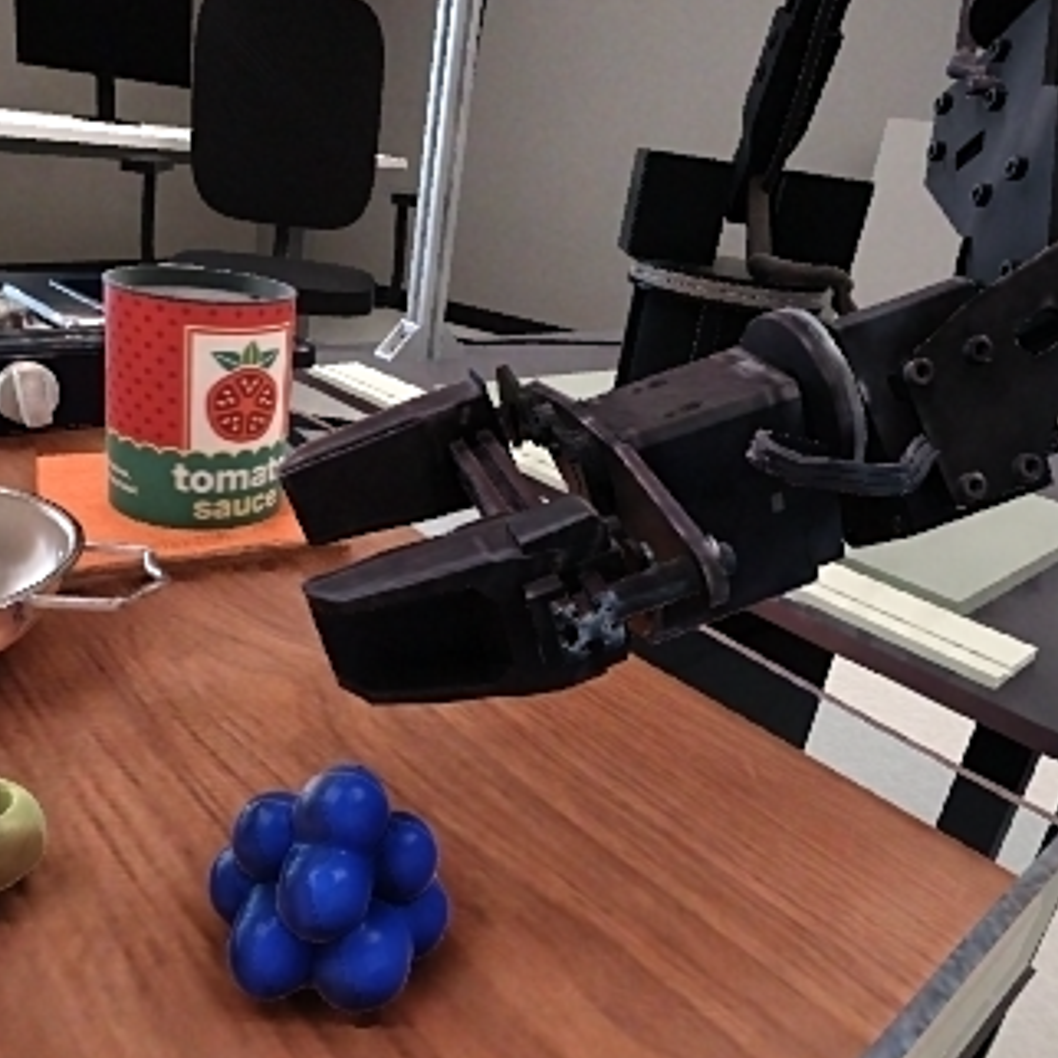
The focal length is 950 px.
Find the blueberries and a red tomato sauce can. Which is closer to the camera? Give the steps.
Blueberries: pixel (336, 892), depth ≈ 16.2 cm
Red tomato sauce can: pixel (205, 415), depth ≈ 31.7 cm
Depths: 16.2 < 31.7
Closer: blueberries
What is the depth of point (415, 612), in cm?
16.3
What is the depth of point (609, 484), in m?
0.185
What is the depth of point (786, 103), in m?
0.409
